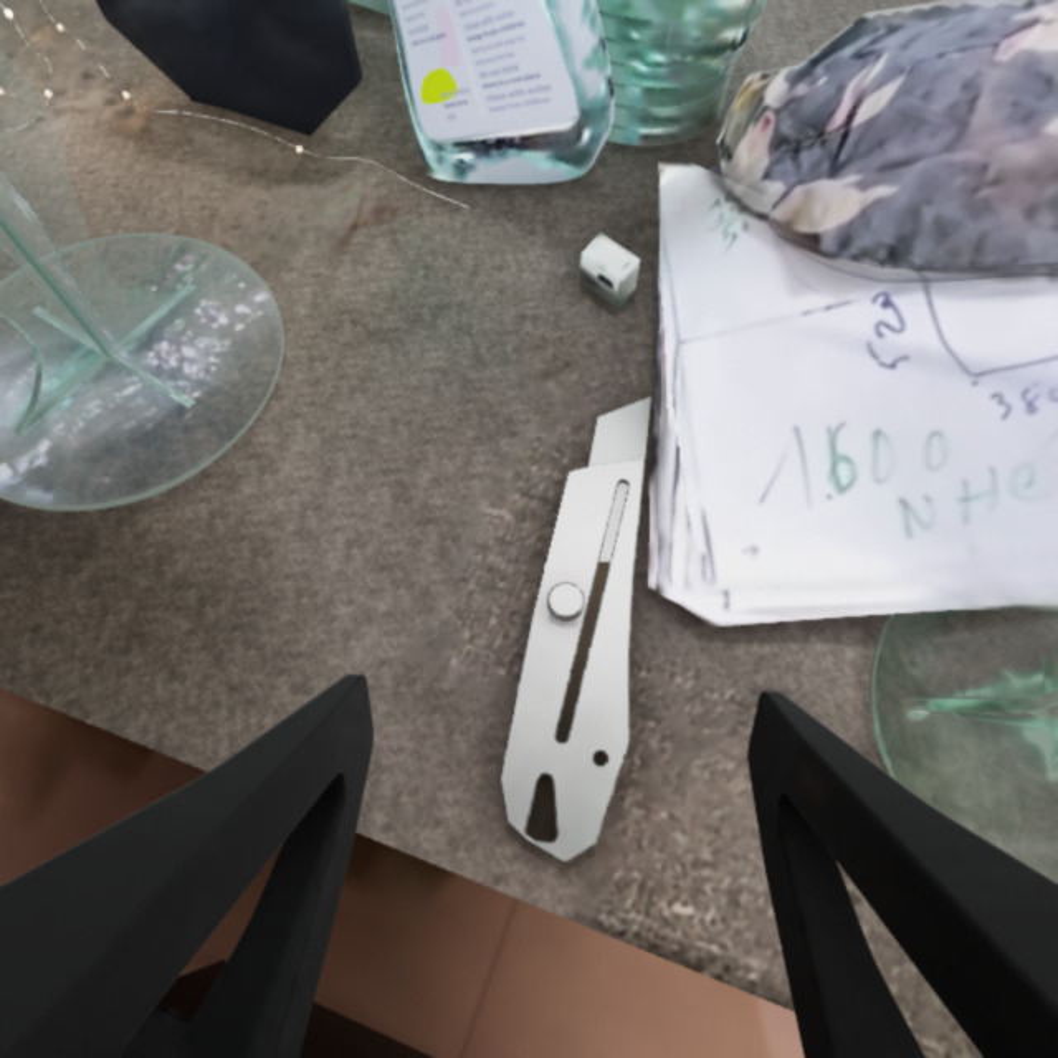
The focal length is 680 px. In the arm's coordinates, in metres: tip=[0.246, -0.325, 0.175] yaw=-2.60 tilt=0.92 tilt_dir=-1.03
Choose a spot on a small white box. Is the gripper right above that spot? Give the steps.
Small white box: pixel (617, 263)
Going straight down, the gripper lands at: (552, 776)
Error right in the image ≈ 0.022 m
Error up in the image ≈ 0.217 m
Image right, in the arm's axes = (cos(yaw), sin(yaw)) = (cos(-2.60), sin(-2.60)) = (-0.857, -0.516)
Image up, in the arm's axes = (-sin(yaw), cos(yaw)) = (0.516, -0.857)
Move = error right * image right + error up * image up = 0.022 * (-0.857, -0.516) + 0.217 * (0.516, -0.857) = (0.093, -0.197) m
Target = tip + move = (0.246, -0.325) + (0.093, -0.197) = (0.339, -0.522) m
Length of the move = sqrt(0.093^2 + (-0.197)^2) = 0.218 m
Lined up (within 0.02 m)? 0.218 >= 0.02, so no
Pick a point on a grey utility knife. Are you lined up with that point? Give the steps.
Grey utility knife: pixel (590, 587)
Going straight down, the gripper lands at: (552, 776)
Error right in the image ≈ 0.012 m
Error up in the image ≈ 0.067 m
Image right, in the arm's axes = (cos(yaw), sin(yaw)) = (cos(-2.60), sin(-2.60)) = (-0.857, -0.516)
Image up, in the arm's axes = (-sin(yaw), cos(yaw)) = (0.516, -0.857)
Move = error right * image right + error up * image up = 0.012 * (-0.857, -0.516) + 0.067 * (0.516, -0.857) = (0.024, -0.064) m
Target = tip + move = (0.246, -0.325) + (0.024, -0.064) = (0.270, -0.389) m
Length of the move = sqrt(0.024^2 + (-0.064)^2) = 0.068 m
Lined up (within 0.02 m)? 0.068 >= 0.02, so no
